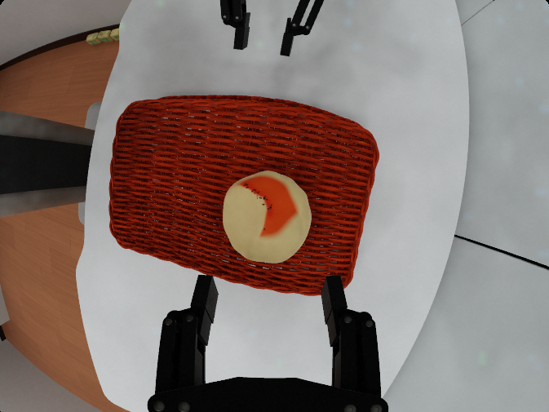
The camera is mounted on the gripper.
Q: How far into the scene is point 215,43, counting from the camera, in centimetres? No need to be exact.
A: Estimated at 25 cm.
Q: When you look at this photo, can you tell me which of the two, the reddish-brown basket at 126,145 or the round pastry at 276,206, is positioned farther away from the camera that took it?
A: the reddish-brown basket
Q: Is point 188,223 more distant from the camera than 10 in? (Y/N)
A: N
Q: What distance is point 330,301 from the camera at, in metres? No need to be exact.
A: The camera is 0.10 m from point 330,301.
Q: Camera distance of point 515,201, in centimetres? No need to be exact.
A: It's 17 cm away.
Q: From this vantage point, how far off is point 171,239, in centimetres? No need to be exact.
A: Looks like 19 cm.
